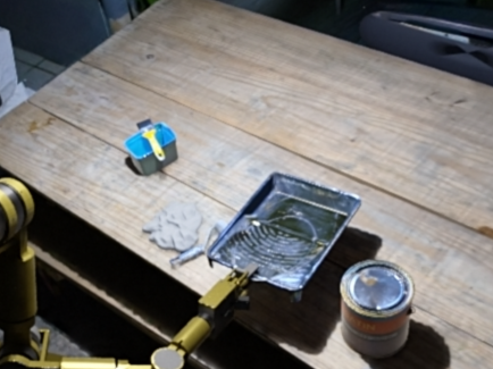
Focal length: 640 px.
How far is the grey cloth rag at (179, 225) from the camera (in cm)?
187.3
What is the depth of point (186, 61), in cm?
233.2
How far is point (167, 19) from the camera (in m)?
2.538
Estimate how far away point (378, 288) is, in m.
1.382
